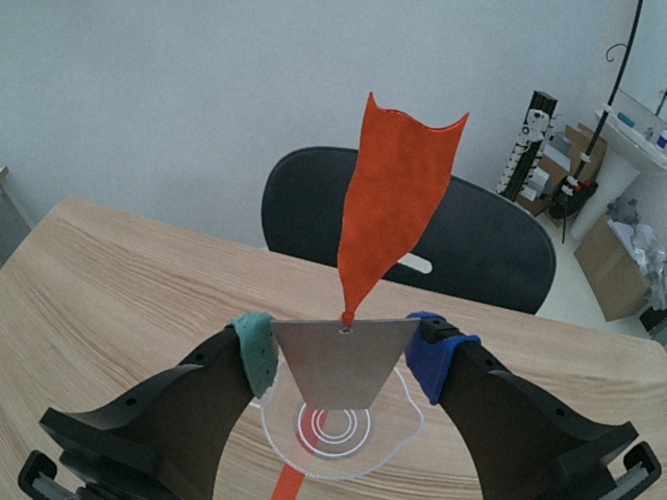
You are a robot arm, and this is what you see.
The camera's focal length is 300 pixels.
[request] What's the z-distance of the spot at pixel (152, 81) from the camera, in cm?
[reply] 65.0 centimetres
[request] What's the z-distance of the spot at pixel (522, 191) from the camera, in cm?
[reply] 132.3 centimetres
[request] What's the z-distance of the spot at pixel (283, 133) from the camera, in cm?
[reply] 94.3 centimetres
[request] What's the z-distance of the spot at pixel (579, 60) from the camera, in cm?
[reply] 96.5 centimetres
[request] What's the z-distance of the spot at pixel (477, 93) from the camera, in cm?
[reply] 102.4 centimetres
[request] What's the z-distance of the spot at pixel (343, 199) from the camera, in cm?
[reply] 42.8 centimetres
